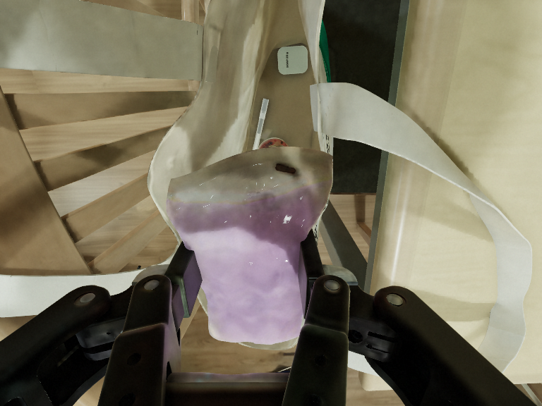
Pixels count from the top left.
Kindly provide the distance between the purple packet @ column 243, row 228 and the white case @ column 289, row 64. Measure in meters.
0.439 m.
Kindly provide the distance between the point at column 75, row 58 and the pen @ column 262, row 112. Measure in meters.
0.400 m.
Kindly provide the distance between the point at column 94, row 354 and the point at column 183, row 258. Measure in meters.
0.040 m.
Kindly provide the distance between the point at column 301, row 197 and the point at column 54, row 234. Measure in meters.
0.191 m.
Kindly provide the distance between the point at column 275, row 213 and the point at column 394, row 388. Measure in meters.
0.069 m.
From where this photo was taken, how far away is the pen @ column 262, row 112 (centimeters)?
50.2 cm.
